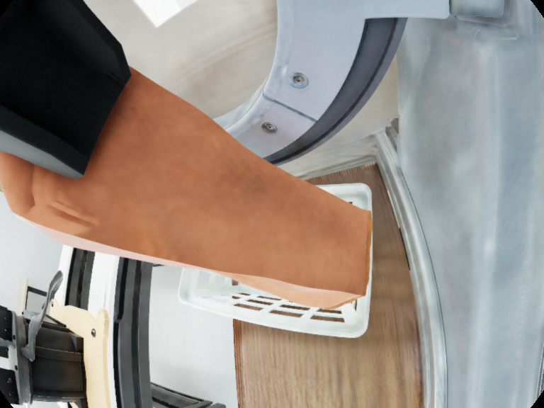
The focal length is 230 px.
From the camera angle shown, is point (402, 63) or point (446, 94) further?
point (402, 63)

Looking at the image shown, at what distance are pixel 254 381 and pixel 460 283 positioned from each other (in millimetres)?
191

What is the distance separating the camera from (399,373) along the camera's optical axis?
127 mm

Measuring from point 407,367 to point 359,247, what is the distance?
0.465ft

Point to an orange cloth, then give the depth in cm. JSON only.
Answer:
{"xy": [210, 196], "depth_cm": 5.4}

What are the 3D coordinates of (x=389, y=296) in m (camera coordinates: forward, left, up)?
(0.160, -0.098, -0.077)

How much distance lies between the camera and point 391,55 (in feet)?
0.168

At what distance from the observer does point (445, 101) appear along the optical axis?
0.209 ft

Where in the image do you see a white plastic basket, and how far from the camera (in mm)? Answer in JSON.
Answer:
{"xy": [360, 319], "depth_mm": 118}

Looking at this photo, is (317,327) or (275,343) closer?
(317,327)

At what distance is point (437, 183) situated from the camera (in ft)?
0.315

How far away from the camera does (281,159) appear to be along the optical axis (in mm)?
127

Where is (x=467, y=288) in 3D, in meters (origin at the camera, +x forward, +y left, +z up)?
(0.073, -0.091, -0.040)

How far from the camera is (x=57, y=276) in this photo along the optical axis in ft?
0.450

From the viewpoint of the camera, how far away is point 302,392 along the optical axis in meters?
0.150

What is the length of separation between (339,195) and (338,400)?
173 millimetres

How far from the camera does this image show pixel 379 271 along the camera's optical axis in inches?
6.82

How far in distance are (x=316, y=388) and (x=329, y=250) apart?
0.160 metres

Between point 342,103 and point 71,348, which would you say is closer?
point 342,103
